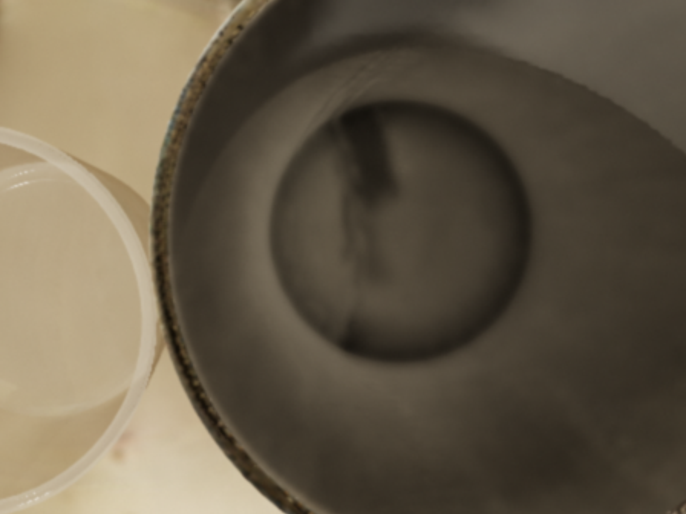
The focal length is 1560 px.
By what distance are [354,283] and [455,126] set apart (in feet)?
0.14

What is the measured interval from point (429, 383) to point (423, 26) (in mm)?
86

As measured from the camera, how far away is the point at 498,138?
352mm

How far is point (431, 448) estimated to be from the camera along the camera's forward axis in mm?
275

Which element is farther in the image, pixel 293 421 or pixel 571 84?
pixel 571 84

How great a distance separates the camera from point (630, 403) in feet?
0.84

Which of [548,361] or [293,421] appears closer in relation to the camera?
[293,421]

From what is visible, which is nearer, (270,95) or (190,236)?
(190,236)

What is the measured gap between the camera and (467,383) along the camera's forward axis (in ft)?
1.06

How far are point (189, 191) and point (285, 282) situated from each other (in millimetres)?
132

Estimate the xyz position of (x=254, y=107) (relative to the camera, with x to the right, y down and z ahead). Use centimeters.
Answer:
(-1.5, -2.5, 26.1)

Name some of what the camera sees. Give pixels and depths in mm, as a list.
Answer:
- tumbler [501,207]: 359 mm

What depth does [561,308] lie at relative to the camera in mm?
319

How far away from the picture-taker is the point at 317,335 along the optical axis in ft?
1.15

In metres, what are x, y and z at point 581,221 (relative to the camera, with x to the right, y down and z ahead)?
(0.048, -0.007, 0.317)

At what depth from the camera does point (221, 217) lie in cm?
26.7

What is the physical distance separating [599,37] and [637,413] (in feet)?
0.20

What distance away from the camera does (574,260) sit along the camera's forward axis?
12.61 inches
